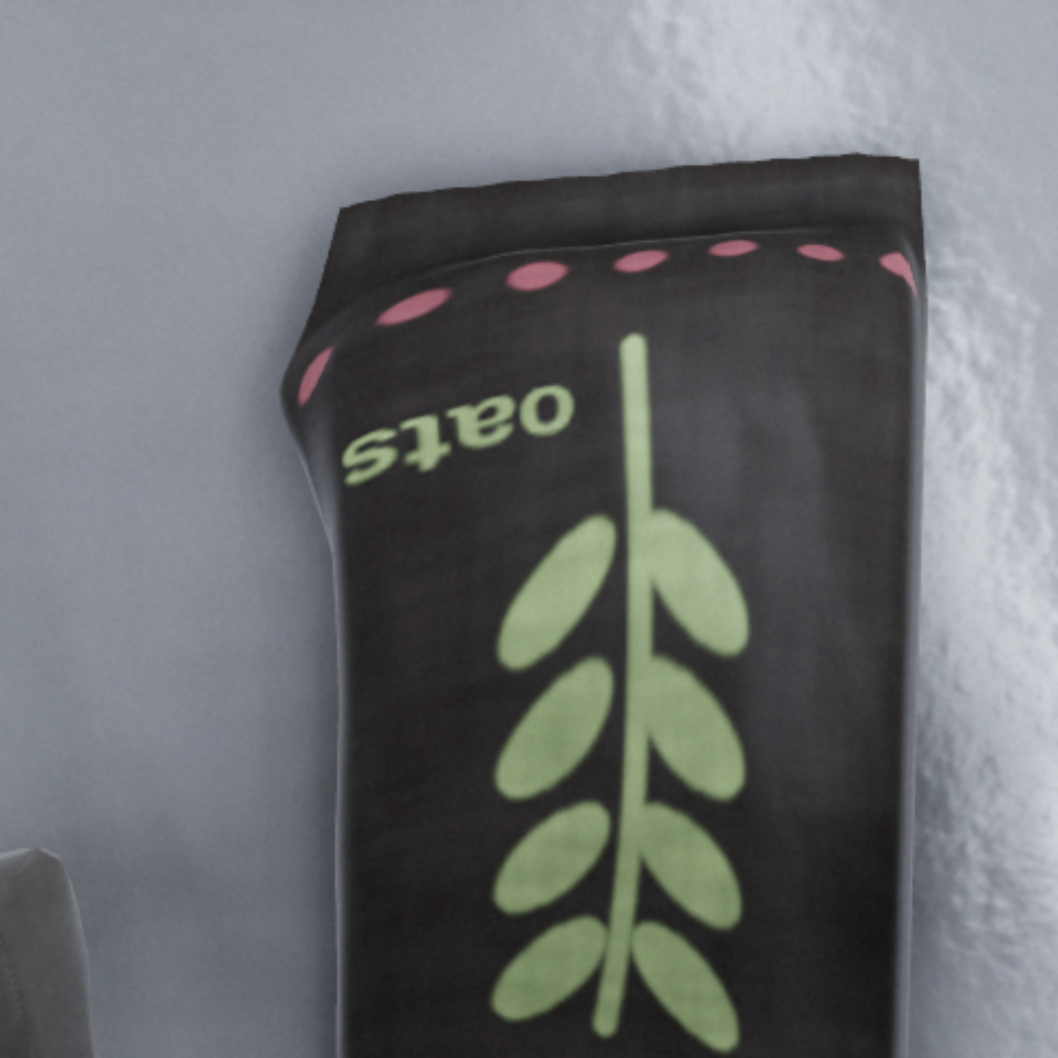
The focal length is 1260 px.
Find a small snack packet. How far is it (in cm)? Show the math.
Pixel: (576, 417)
Endpoints: (335, 605), (919, 605)
Size in pixels = 919 - 335 = 584 px
Real size ≈ 5.4 cm
Depth = focal length × real size / size in pixels = 1260 × 5.4 / 584 = 11.7 cm
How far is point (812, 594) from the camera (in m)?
0.114
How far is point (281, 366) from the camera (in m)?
0.128
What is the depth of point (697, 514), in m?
0.112
